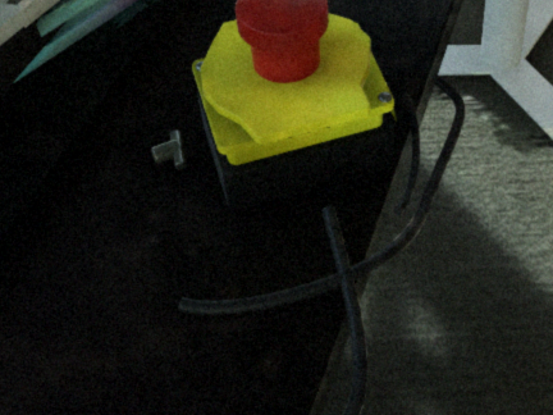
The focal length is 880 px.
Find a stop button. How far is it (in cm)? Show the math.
Location: (291, 73)
Edge pixels: (201, 109), (374, 60)
Apparent size = √((374 - 201)² + (109 - 60)²) = 180 px
Actual size ≈ 8.0 cm
Distance from the camera = focal length × actual size / apparent size = 880 × 8.0 / 180 = 39.1 cm
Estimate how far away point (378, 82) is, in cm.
39.8
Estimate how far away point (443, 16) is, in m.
0.500
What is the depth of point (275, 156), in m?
0.389
